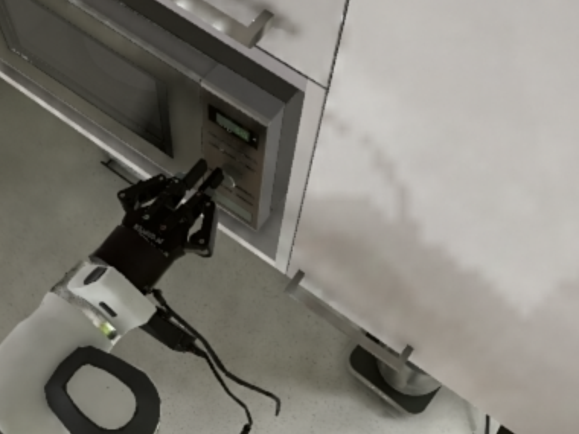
Compute the depth of point x=207, y=104 in camera coordinates. (in cm) Tell me briefly.
Answer:
Estimated at 76.6 cm.
What depth does the camera see point x=73, y=17 at, in cm? Tell me briefly.
Answer:
Point x=73, y=17 sits about 80.1 cm away.
How far is point x=165, y=51 from where the picture was taken, in cm? Tell me briefly.
Answer:
Somewhere near 75.7 cm.
What distance is point x=329, y=344 from the camera at, in cm? Tell me briefly.
Answer:
The depth is 144.9 cm.
How far is point x=247, y=402 from me, looking through this camera, in cm? Tell me briefly.
Answer:
It's 138.4 cm away.
